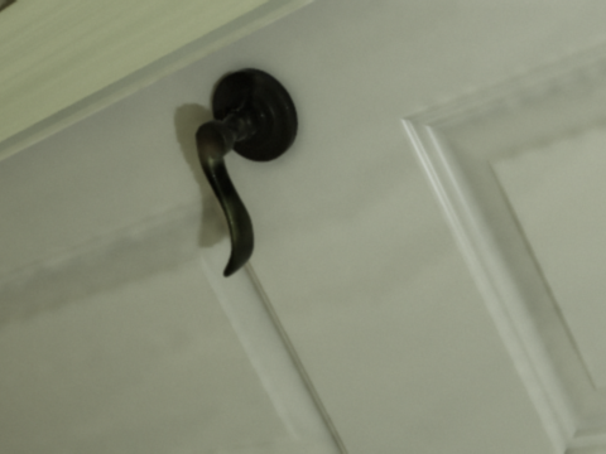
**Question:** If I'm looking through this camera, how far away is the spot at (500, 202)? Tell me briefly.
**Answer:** Roughly 27.2 inches from the viewpoint.

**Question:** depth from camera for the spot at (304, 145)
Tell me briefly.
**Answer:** Maybe 29.4 inches.

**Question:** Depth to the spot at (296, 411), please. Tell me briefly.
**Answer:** Looks like 34.2 inches.

